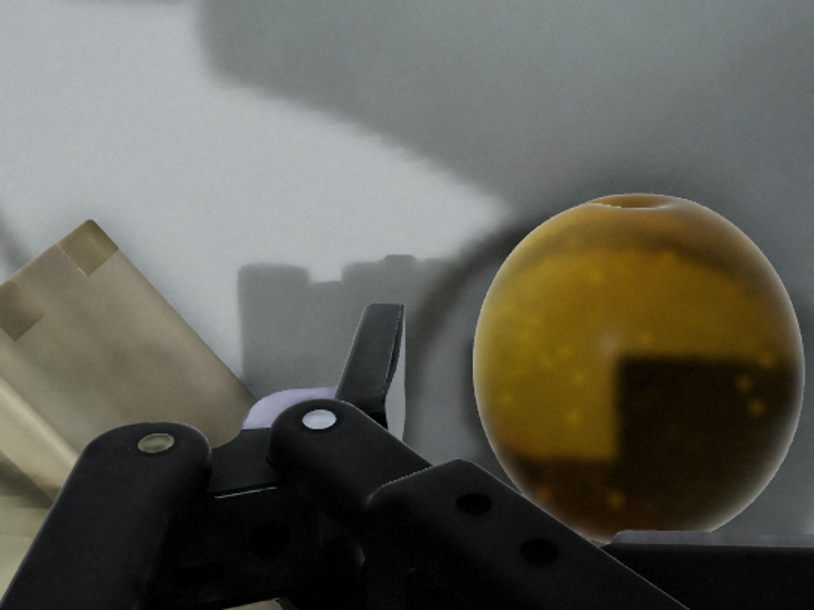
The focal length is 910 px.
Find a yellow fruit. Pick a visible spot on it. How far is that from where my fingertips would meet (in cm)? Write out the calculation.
Where the fingertips would meet: at (636, 327), depth ~ 17.3 cm
Yellow fruit: at (639, 301), depth ~ 13.7 cm
Forward = object depth - fingertip depth = 13.7 - 17.3 = -3.6 cm
Right of the fingertips ~ -0.5 cm
Down from the fingertips ~ -0.9 cm
Distance = sqrt(forward**2 + right**2 + down**2) = sqrt((-3.6)**2 + (-0.5)**2 + (-0.9)**2) = 3.7 cm
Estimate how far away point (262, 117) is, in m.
0.178
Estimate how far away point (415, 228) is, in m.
0.186
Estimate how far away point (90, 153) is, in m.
0.180
